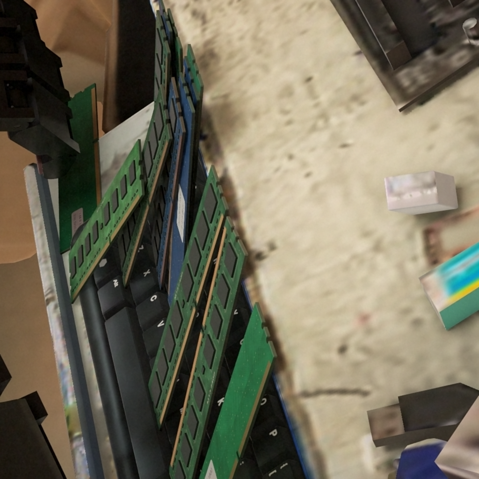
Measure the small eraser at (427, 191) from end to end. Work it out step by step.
Physical span ≈ 2.7 cm
Edges: (386, 197), (455, 188)
Apparent span = √((455 - 386)² + (197 - 188)²) = 70 px
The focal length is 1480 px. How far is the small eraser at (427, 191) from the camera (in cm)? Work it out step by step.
Distance = focal length × physical span / apparent span = 1480 × 2.7 / 70 = 57.1 cm
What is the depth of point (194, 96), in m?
0.635
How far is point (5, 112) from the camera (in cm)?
78.1
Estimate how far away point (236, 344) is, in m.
0.687
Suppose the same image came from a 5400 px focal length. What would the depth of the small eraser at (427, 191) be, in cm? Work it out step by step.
Distance = focal length × physical span / apparent span = 5400 × 2.7 / 70 = 208.3 cm
